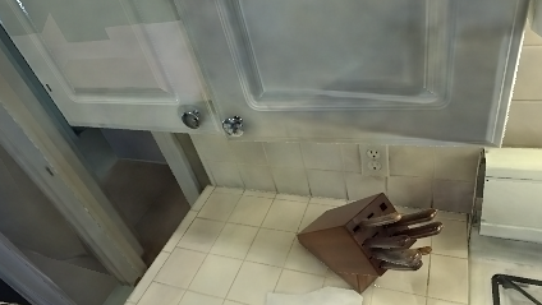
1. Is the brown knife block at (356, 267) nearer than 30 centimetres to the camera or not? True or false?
false
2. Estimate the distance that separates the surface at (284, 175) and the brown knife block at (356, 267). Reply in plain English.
In the real scene, the surface at (284, 175) and the brown knife block at (356, 267) are separated by 38.8 centimetres, point to point.
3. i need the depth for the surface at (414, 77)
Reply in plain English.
The surface at (414, 77) appears at a camera distance of 40.1 centimetres.
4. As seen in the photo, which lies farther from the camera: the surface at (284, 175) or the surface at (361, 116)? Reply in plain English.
In this photo, of the surface at (284, 175) and the surface at (361, 116), the more distant one is the surface at (284, 175).
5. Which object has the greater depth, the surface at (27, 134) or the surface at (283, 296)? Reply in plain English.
As for the surface at (27, 134) and the surface at (283, 296), the farther away is the surface at (27, 134).
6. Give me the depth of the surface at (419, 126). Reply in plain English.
The camera sees the surface at (419, 126) at a depth of 44.0 centimetres.
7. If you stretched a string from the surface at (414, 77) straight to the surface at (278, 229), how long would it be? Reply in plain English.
The direct distance between the surface at (414, 77) and the surface at (278, 229) works out to 69.0 centimetres.
